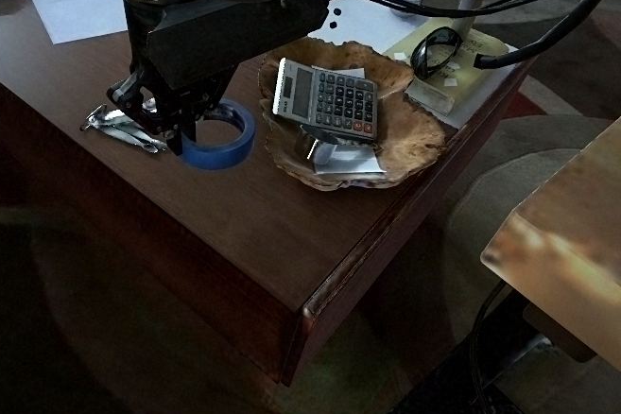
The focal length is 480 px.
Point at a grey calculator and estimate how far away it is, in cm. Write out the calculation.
Location: (312, 93)
Edges: (276, 87), (377, 113)
Span in pixels = sqrt((377 - 276)^2 + (113 - 87)^2) = 104 px
Actual span: about 14.3 cm
Depth = focal length * actual span / span in pixels = 480 * 14.3 / 104 = 66.0 cm
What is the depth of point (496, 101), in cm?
73.7
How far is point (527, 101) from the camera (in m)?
1.454
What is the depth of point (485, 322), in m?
0.597
